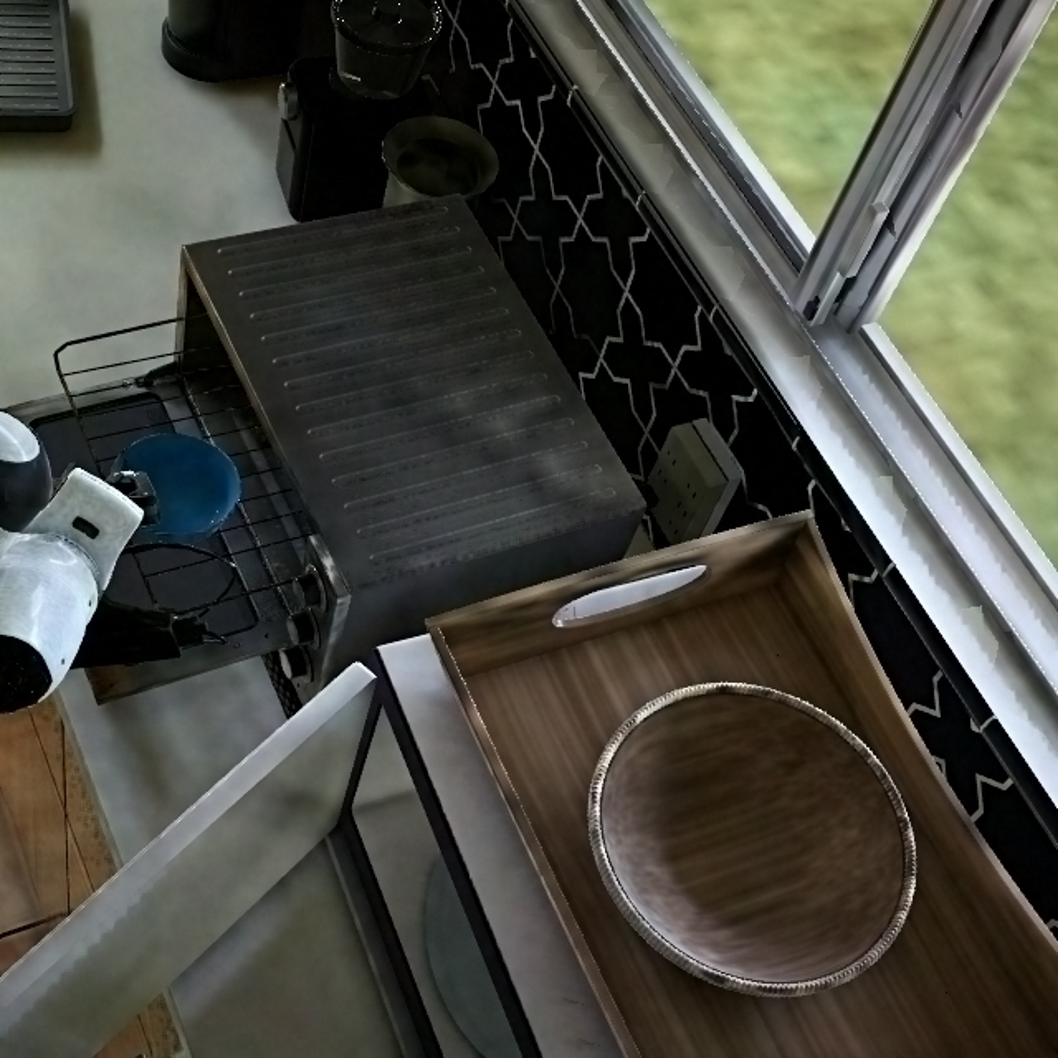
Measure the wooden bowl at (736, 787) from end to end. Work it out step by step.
Physical size ≈ 24.9 cm
Opposite edges: (629, 717), (874, 962)
Size in the image = √((874 − 629)² + (962 − 717)²) = 346 px
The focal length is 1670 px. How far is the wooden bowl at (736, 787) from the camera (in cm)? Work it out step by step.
Distance from the camera = focal length × physical size ÷ size in the image = 1670 × 24.9 ÷ 346 = 120.2 cm
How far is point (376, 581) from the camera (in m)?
1.42
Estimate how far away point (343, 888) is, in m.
1.52
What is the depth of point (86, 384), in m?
1.79
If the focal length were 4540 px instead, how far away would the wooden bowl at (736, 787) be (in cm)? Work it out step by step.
Distance from the camera = focal length × physical size ÷ size in the image = 4540 × 24.9 ÷ 346 = 326.7 cm
